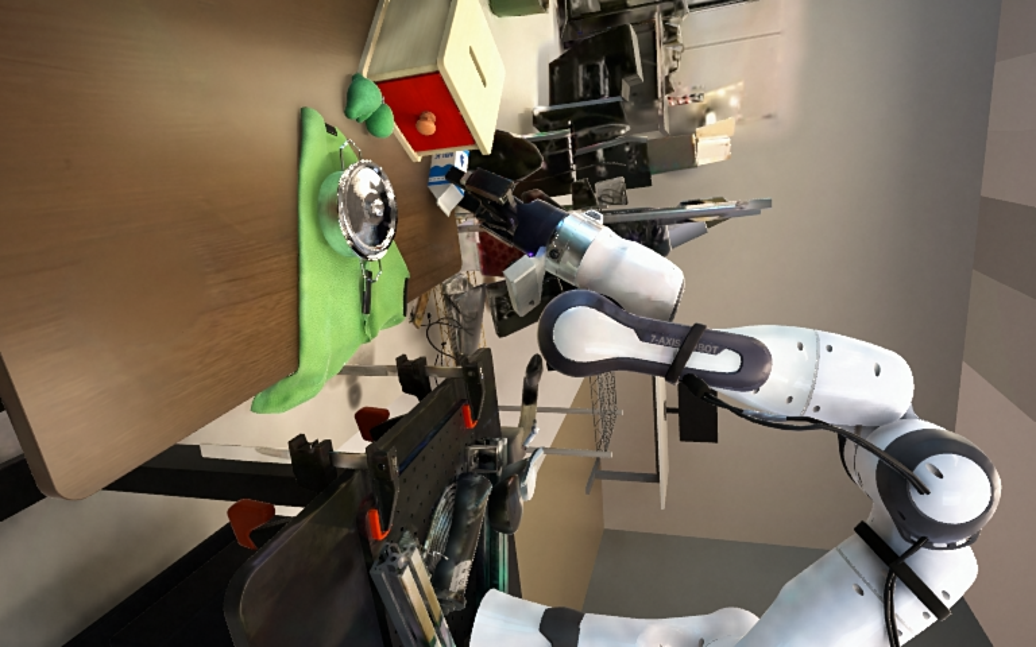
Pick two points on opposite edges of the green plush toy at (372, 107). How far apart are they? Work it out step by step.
Actual size ≈ 5.8 cm
Opposite edges: (348, 91), (393, 122)
Apparent size = √((393 − 348)² + (122 − 91)²) = 55 px
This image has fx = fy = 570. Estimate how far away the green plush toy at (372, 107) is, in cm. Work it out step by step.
Distance from the camera = focal length × actual size / apparent size = 570 × 5.8 / 55 = 60.1 cm
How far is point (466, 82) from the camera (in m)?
0.65
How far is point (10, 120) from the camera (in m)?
0.32
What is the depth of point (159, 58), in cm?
40.5
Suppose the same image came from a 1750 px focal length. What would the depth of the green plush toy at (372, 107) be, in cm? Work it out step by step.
Distance from the camera = focal length × actual size / apparent size = 1750 × 5.8 / 55 = 184.5 cm
